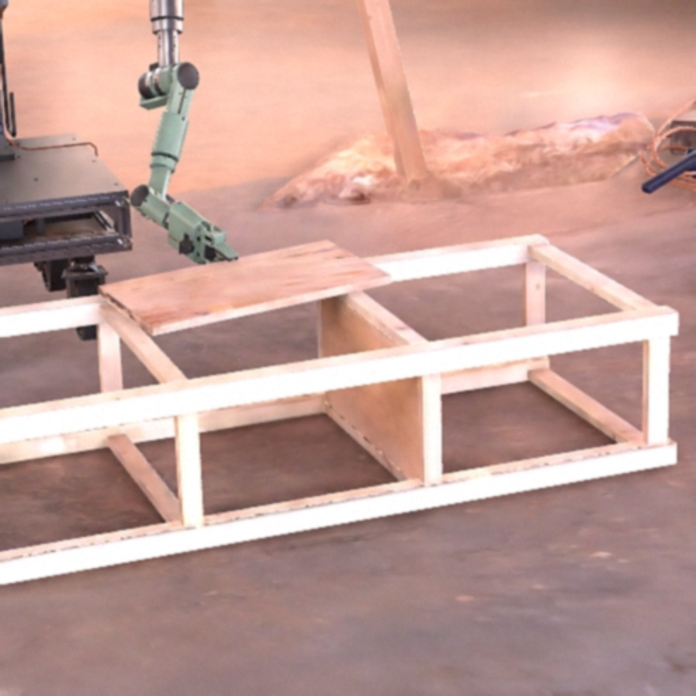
d(the light brown wooden board at column 139, row 303, the spot at column 128, row 428) ... 0.3 meters.
camera depth of the light brown wooden board at column 139, row 303 ... 4.3 meters.
closer: the spot at column 283, row 294 or the spot at column 65, row 272 ... The spot at column 283, row 294.
larger camera distance the spot at column 279, row 196 or the spot at column 174, row 49 ... The spot at column 279, row 196.
